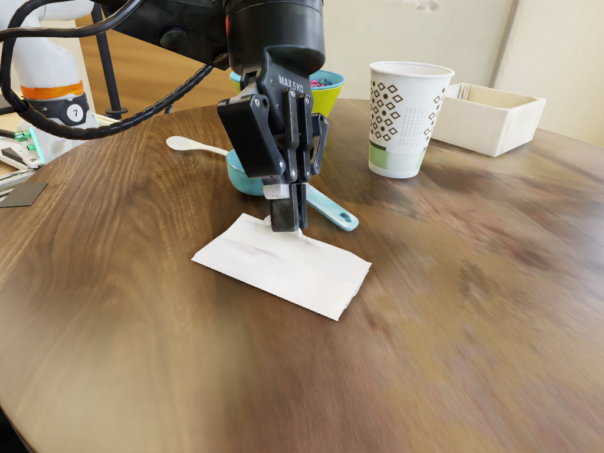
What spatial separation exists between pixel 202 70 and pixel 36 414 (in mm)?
382

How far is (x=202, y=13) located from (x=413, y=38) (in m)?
1.83

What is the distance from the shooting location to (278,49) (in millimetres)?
259

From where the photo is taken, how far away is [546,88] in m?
1.69

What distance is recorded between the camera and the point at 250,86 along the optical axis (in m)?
0.26

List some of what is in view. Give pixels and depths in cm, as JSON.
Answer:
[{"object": "blue scoop", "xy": [311, 199], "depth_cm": 34.6}, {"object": "off-white spoon", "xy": [184, 143], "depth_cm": 49.3}, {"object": "white paper towel", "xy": [323, 285], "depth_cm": 26.4}, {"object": "white paper cup", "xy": [406, 117], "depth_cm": 39.2}, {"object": "cream wooden box", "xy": [504, 114], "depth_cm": 48.1}]

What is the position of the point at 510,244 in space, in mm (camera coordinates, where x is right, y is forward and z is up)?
(179, 327, -15)

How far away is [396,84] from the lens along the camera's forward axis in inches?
14.84

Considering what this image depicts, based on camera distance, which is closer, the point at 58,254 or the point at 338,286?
the point at 338,286

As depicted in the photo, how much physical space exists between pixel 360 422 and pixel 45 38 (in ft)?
2.90

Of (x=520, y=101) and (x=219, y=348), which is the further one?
(x=520, y=101)

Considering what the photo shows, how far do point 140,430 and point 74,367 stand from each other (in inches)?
2.25

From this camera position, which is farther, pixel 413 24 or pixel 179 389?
pixel 413 24

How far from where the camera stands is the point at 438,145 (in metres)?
0.54

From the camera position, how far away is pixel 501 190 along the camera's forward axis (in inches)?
16.55

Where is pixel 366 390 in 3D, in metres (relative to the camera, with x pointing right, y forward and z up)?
(0.034, 0.200, -0.086)

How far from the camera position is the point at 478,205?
1.271ft

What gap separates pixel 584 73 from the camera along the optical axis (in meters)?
1.61
